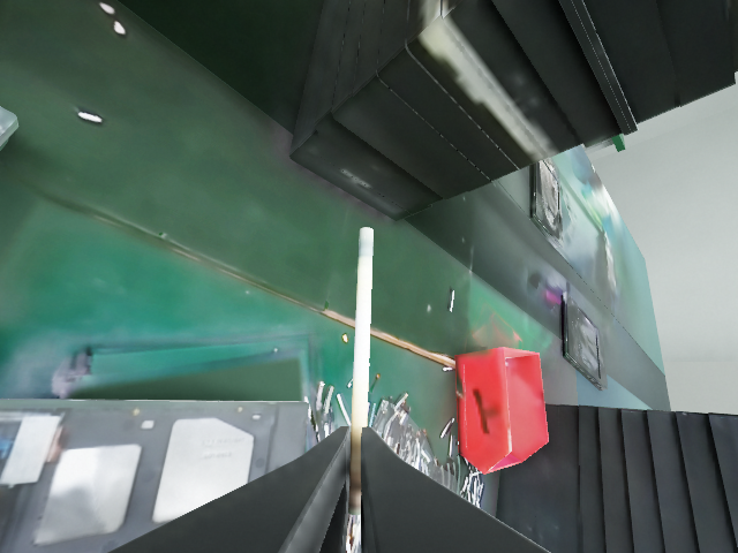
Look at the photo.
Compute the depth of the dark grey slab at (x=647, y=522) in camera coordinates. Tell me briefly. About 323 millimetres.
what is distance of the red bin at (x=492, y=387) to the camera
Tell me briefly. Looks like 379 millimetres.
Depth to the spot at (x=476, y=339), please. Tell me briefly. Around 475 millimetres.
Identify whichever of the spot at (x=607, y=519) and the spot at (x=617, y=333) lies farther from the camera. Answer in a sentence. The spot at (x=617, y=333) is more distant.
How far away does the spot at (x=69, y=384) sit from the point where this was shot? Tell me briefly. Close to 183 millimetres.
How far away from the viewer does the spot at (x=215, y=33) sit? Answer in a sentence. It's 286 millimetres away.
